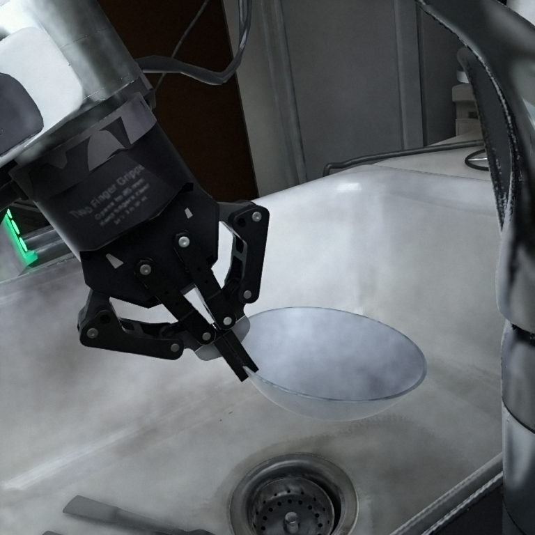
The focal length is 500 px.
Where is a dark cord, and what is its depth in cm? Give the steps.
Location: (334, 166)
Opposite edges: (323, 170), (480, 139)
Size in the image = √((480 - 323)² + (170 - 139)²) = 160 px
Actual size ≈ 22.3 cm
Distance from the camera = focal length · actual size / size in the image = 500 · 22.3 / 160 = 69.7 cm
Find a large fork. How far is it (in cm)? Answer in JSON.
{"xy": [106, 510], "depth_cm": 45.8}
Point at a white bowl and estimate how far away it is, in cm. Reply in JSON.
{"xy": [321, 368], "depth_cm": 38.4}
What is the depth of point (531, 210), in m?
0.126
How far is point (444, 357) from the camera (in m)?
0.559
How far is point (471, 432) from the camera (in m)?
0.474
